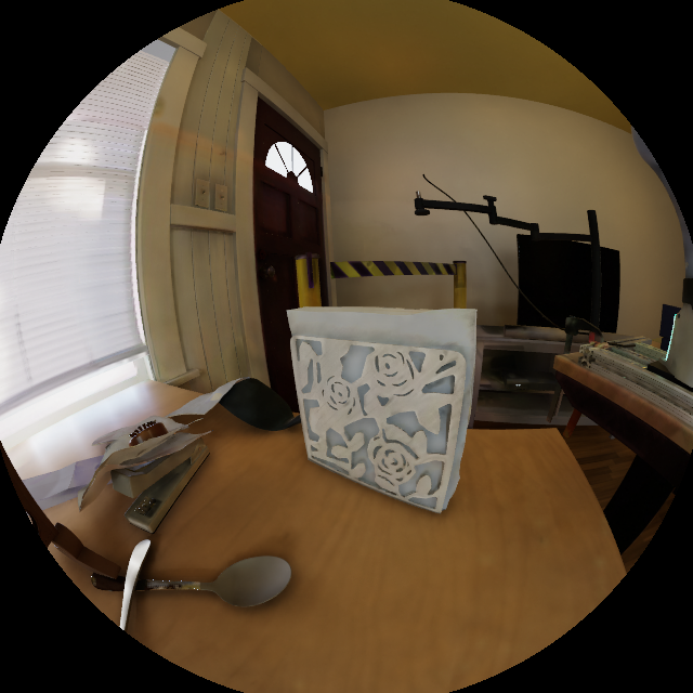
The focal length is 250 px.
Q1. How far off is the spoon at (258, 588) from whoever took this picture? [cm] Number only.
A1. 11

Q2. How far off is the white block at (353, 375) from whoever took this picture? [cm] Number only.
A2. 20

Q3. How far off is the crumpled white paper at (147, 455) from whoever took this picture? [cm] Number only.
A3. 18

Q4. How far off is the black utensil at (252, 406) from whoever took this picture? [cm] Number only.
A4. 34

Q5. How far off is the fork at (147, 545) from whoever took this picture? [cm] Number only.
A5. 11

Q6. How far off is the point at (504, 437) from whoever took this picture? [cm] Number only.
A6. 26

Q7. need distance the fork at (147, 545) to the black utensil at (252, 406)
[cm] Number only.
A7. 24

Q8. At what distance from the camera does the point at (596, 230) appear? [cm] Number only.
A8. 38

